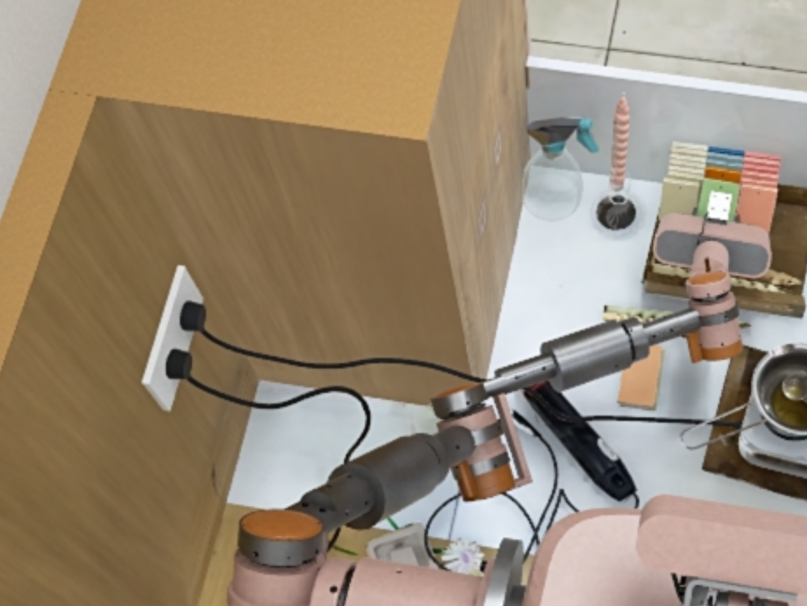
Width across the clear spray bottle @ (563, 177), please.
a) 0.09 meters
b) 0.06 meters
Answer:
a
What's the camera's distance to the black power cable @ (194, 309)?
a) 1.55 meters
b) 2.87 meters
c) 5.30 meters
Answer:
a
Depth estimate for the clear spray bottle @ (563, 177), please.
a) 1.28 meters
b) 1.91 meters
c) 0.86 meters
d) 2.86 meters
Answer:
b
